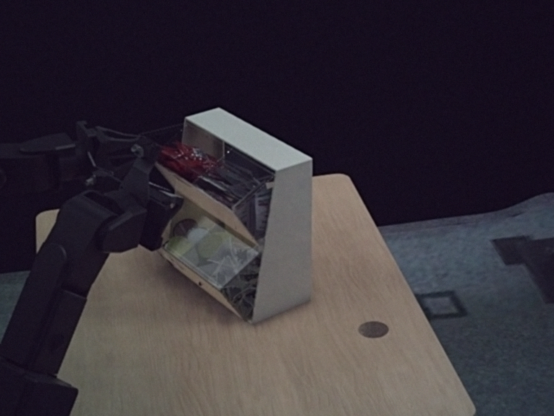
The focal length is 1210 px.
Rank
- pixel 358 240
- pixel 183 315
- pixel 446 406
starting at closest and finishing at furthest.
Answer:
pixel 446 406 < pixel 183 315 < pixel 358 240

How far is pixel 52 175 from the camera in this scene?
1851 millimetres

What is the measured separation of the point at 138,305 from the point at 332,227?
0.402 m

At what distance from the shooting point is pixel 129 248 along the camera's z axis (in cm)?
152.8

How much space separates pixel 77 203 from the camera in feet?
4.872

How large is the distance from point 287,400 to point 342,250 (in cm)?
43.5

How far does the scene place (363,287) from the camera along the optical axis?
6.513ft

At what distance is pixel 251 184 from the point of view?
1.908 meters

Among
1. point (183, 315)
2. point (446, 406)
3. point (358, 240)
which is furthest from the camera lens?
point (358, 240)

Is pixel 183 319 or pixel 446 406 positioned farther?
pixel 183 319

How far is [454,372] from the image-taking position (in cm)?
176.4

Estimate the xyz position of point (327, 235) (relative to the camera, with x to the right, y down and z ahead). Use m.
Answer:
(0.090, 0.049, 2.147)

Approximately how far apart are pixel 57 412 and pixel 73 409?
11.09 inches

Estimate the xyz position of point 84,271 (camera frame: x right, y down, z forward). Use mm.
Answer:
(-235, 77, 1481)

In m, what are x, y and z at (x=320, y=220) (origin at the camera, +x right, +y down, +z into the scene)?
(0.079, 0.023, 2.199)

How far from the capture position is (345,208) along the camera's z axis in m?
2.236

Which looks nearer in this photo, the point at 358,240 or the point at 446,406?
the point at 446,406

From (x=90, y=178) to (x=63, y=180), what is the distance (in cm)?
8.0

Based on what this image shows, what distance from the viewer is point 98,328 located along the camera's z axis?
1.917m

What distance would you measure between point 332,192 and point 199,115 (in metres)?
0.381

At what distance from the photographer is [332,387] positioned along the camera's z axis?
5.731 ft

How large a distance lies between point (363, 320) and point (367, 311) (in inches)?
1.02

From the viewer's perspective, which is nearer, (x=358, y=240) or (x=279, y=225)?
(x=279, y=225)
